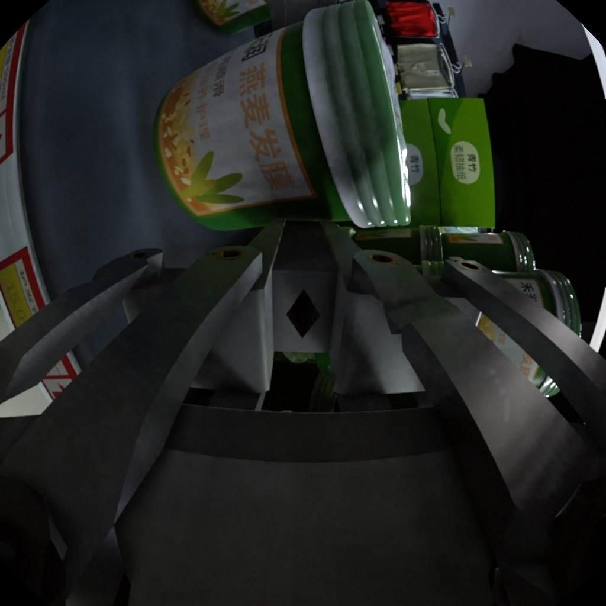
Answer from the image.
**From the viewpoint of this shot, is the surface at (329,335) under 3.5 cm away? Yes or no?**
no

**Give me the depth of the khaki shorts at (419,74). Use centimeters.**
It's roughly 108.6 cm from the lens.

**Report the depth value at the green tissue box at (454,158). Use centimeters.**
Roughly 29.2 cm.

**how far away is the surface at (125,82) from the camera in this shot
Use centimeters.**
Around 11.1 cm.

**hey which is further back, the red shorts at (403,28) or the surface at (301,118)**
It's the red shorts at (403,28).

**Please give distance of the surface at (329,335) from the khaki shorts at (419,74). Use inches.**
Around 71.5 in, point to point.

